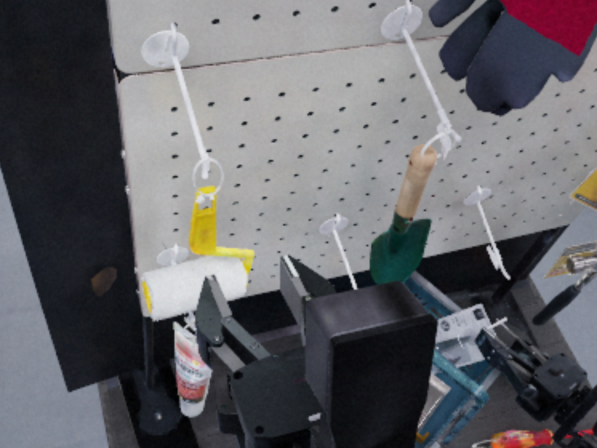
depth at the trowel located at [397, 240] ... 66.2cm.
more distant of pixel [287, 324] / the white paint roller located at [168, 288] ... Pixel [287, 324].
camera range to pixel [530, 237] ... 110.7cm.
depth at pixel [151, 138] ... 55.6cm.
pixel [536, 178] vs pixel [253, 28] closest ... Pixel [253, 28].
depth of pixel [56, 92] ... 54.9cm.
